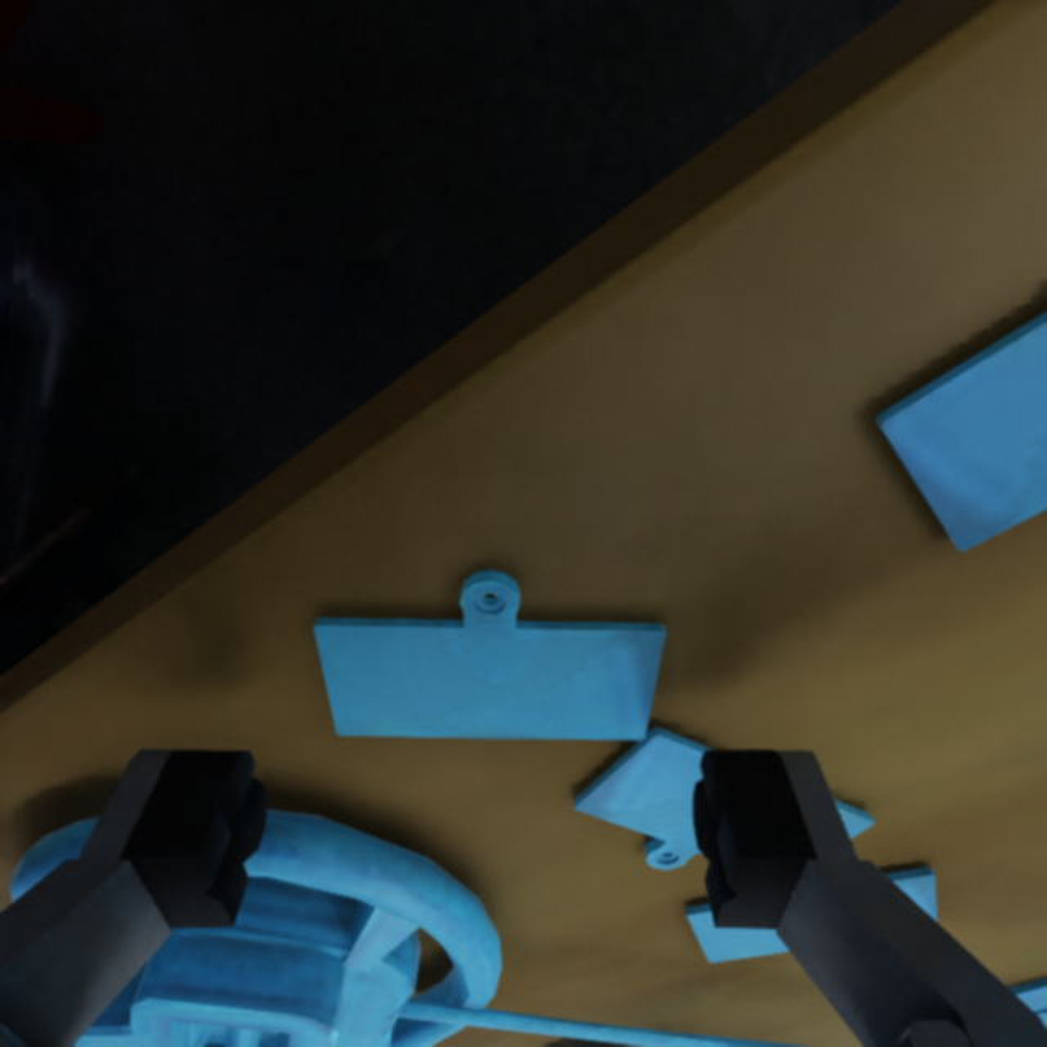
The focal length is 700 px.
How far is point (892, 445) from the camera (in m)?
0.086
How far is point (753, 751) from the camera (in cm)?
9.8
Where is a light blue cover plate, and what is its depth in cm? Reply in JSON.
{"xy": [437, 692], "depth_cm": 11.2}
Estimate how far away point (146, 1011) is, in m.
0.123
